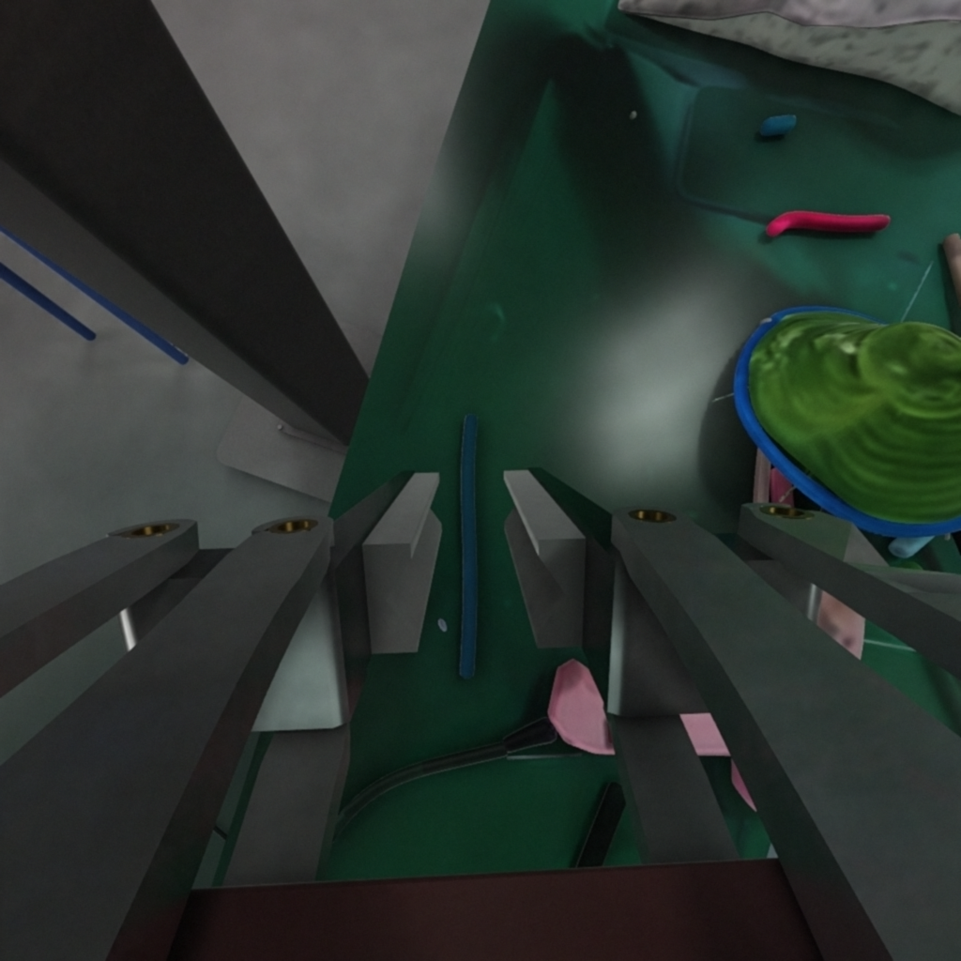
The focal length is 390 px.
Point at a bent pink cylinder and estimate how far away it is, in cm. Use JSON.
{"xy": [780, 224], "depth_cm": 20.2}
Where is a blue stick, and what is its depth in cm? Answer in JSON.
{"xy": [468, 572], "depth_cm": 17.0}
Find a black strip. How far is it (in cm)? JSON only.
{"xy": [593, 852], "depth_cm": 15.1}
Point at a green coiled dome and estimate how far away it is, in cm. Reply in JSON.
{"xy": [857, 391], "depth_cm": 15.4}
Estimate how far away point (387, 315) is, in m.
1.005
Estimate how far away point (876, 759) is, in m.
0.017
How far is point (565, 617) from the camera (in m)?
0.064
